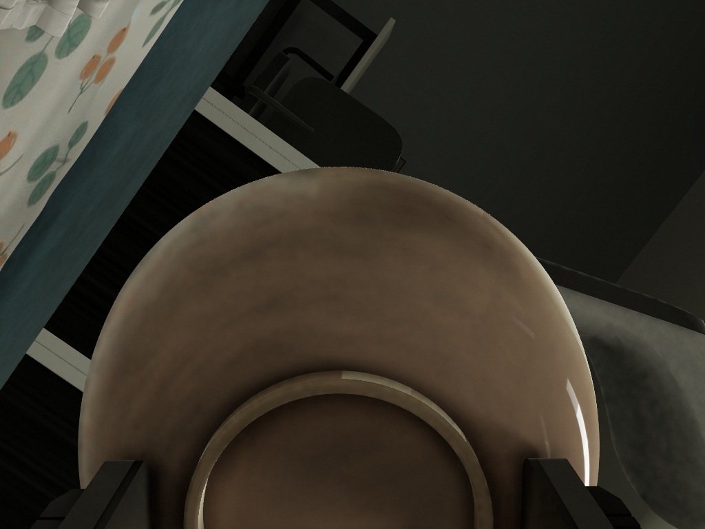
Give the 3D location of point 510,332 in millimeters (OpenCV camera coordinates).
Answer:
(28, 12, 152)

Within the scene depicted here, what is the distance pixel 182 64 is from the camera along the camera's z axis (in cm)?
73.2

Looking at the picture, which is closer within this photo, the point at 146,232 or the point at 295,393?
the point at 295,393

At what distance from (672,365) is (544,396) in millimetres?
378

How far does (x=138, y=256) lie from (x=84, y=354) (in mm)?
202

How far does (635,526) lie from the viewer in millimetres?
128

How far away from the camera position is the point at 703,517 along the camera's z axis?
506 millimetres

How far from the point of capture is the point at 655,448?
50.8 cm

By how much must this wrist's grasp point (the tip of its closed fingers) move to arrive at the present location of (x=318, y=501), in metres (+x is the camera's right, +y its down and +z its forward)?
(-0.003, -0.002, 0.000)

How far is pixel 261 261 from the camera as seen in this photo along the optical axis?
15.2cm

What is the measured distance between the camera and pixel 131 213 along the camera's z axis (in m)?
1.579

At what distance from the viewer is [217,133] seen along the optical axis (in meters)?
1.637

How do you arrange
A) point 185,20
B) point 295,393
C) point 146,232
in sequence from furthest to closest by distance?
1. point 146,232
2. point 185,20
3. point 295,393

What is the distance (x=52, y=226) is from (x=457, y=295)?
60.5 centimetres

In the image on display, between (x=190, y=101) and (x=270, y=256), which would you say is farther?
(x=190, y=101)

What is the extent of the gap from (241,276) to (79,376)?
4.740ft

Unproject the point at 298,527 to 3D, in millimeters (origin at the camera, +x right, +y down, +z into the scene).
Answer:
(-10, 47, 149)

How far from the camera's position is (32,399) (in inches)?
56.94

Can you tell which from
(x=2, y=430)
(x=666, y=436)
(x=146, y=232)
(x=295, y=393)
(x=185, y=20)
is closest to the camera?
(x=295, y=393)

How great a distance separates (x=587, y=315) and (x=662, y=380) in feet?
0.200

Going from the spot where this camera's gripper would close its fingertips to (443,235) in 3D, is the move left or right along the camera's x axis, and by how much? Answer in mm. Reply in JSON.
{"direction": "right", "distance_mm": 20}

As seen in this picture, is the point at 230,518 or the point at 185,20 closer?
the point at 230,518

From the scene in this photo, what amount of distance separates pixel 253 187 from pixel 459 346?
0.065m

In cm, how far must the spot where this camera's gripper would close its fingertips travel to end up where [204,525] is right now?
2.4

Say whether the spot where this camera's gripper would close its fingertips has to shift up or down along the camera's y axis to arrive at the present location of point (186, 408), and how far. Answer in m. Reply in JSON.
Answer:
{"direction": "up", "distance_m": 0.019}

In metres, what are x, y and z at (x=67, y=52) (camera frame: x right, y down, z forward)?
(-0.158, -0.117, 0.467)

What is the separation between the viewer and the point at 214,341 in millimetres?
146
